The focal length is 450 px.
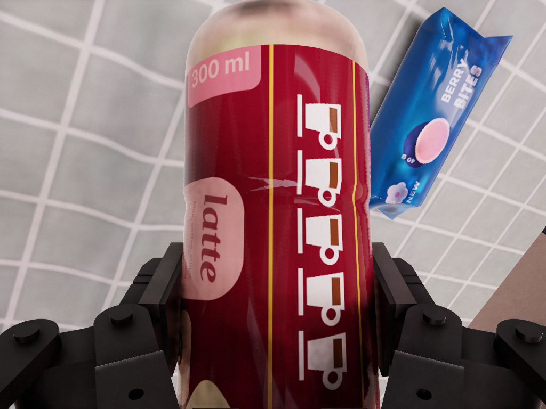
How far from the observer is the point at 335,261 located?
0.108m

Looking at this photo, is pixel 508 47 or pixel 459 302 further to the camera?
pixel 459 302

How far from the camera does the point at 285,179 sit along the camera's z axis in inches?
4.24

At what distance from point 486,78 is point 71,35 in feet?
0.658

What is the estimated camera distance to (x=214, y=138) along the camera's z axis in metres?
0.114

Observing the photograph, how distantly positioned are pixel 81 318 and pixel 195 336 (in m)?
0.173

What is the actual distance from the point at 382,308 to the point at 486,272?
0.308 meters

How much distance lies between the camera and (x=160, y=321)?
111 mm

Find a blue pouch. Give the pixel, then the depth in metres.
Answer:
(442, 65), 0.221 metres

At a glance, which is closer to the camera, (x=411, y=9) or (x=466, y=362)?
(x=466, y=362)

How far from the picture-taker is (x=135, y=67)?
195 millimetres

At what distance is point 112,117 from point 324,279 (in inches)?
5.53

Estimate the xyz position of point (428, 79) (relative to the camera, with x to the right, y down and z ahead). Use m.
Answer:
(0.076, -0.062, 0.222)

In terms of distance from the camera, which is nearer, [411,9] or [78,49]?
[78,49]

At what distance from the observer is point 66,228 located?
226mm

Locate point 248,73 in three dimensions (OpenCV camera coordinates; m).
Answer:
(-0.006, -0.033, 0.112)

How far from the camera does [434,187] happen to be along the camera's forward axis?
30.6cm

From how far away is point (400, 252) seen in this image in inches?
12.96
